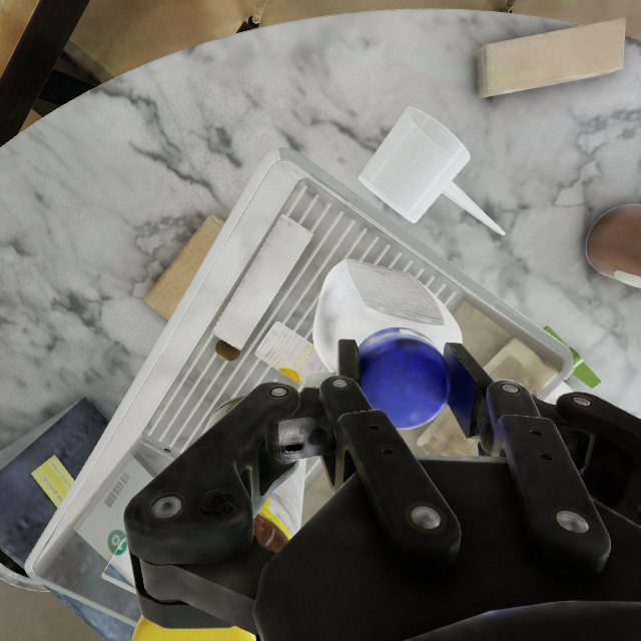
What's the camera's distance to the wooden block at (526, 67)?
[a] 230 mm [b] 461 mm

a

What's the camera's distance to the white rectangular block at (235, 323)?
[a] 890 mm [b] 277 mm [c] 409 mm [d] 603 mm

b

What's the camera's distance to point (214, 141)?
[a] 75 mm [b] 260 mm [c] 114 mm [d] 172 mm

b

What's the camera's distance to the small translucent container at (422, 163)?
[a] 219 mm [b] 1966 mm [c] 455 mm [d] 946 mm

a

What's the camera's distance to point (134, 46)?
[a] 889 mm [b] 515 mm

a

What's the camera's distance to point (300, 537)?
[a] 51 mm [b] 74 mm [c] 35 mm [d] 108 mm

b

